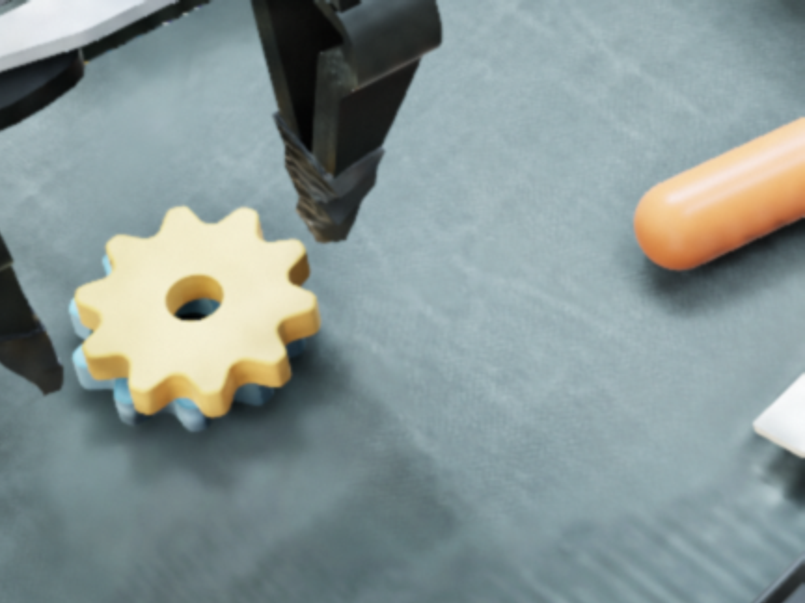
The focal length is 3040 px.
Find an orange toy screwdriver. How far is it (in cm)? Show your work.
Pixel: (692, 214)
Edge pixels: (711, 159), (749, 241)
Apparent size = √((749 - 711)² + (241 - 159)²) = 90 px
Real size ≈ 2.0 cm
Distance from the camera = focal length × real size / apparent size = 3040 × 2.0 / 90 = 67.6 cm
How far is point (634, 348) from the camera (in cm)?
65.6
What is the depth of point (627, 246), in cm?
67.3
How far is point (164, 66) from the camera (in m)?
0.73
